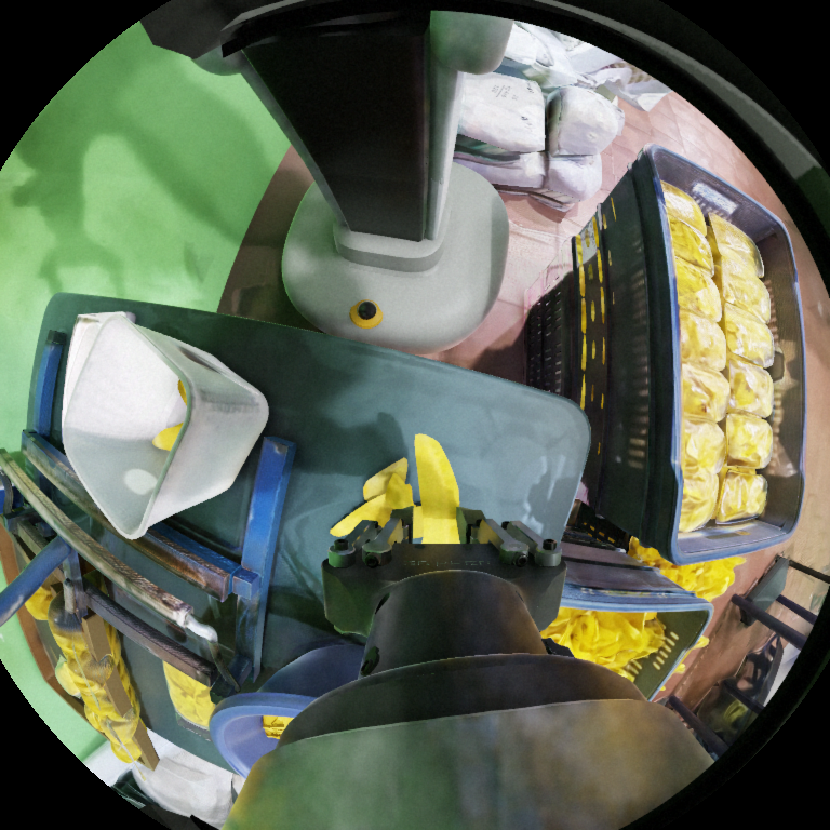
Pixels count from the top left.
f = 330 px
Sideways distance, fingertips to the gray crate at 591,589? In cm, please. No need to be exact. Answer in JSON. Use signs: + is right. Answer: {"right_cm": 24}
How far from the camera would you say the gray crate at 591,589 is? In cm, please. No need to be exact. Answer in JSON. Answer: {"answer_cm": 39}
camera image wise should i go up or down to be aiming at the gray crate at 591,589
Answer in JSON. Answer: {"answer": "down"}
